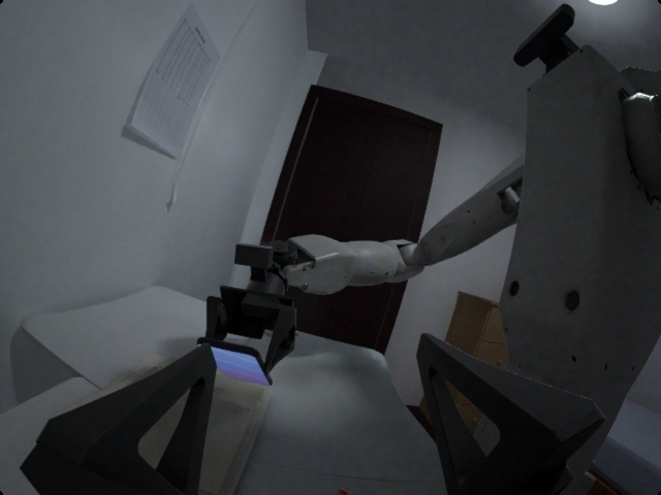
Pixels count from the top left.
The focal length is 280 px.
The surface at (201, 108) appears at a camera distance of 80.9 centimeters.
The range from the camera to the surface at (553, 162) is 31.1 centimeters.
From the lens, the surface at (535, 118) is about 36.0 centimeters away.
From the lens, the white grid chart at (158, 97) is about 56.8 centimeters away.
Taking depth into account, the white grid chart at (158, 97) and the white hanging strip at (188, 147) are 26.0 centimeters apart.
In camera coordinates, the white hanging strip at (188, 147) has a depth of 82.0 centimeters.
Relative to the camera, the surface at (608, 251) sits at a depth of 20.7 centimeters.
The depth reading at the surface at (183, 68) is 62.1 centimeters.
